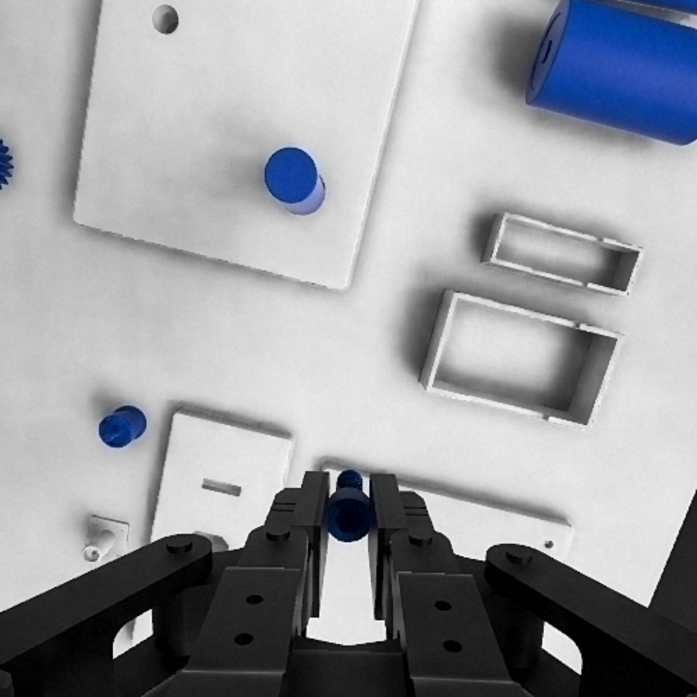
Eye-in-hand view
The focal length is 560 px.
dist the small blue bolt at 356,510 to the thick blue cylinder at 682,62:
17.2 cm
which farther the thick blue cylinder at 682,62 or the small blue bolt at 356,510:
the thick blue cylinder
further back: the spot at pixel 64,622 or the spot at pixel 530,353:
the spot at pixel 530,353
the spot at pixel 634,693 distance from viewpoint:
7.7 cm
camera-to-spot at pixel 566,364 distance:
22.9 cm
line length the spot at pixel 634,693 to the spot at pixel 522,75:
20.5 cm
